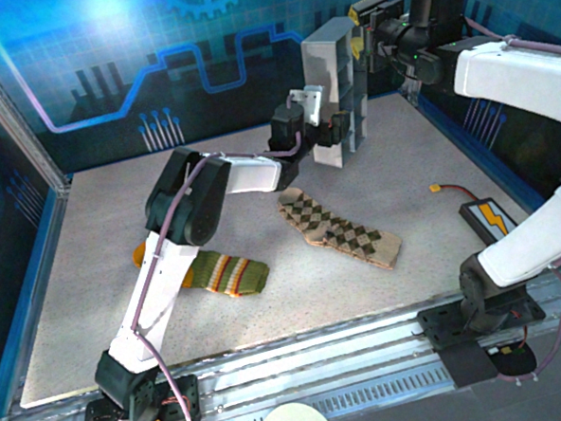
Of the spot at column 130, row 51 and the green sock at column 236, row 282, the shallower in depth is the green sock at column 236, row 282.
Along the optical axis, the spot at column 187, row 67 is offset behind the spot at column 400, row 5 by 0.371 metres.
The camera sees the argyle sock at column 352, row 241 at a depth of 0.793 metres.
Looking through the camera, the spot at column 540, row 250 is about 0.460 metres away.
